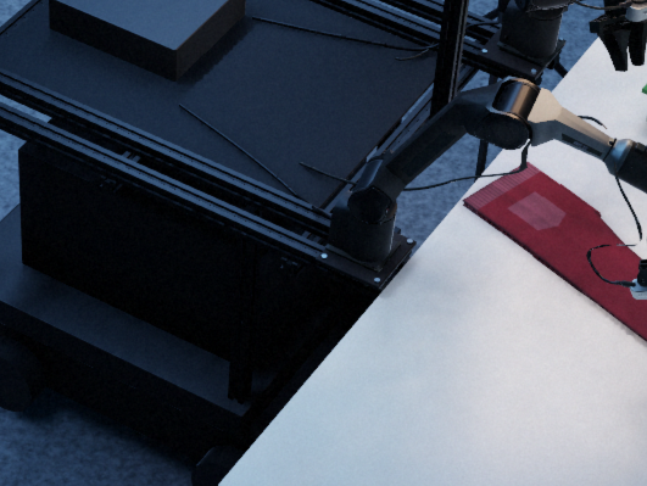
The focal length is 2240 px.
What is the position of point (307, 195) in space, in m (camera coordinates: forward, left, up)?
(3.606, 0.025, 0.076)

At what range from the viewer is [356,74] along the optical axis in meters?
3.84

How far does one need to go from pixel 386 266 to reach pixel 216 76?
1.822 feet

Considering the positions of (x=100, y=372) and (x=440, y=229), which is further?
(x=100, y=372)

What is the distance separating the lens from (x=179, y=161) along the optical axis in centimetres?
361.2

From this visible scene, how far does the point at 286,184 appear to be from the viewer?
3.61 metres

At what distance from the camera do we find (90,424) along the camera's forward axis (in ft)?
13.79

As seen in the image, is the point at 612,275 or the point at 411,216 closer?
the point at 612,275

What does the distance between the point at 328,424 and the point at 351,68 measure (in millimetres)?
832

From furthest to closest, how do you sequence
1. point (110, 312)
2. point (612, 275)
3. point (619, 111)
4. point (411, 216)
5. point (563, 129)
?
point (411, 216), point (110, 312), point (619, 111), point (612, 275), point (563, 129)

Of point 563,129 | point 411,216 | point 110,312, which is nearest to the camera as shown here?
point 563,129

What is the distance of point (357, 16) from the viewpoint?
155.59 inches

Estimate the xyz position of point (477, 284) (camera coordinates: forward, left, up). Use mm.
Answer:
(3467, -237, -64)

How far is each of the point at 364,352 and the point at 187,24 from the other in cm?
75.6

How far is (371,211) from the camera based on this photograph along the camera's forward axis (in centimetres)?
335.9

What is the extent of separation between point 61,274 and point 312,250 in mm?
765

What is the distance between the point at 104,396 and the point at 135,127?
65.5cm

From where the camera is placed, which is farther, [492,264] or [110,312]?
[110,312]

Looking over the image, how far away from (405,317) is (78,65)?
2.595 feet

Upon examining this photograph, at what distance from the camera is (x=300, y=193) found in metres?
3.61

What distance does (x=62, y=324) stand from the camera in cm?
403.3

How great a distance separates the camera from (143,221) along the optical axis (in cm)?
388.4

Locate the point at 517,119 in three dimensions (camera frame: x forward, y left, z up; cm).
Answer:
(315.8, -27.2, 17.3)
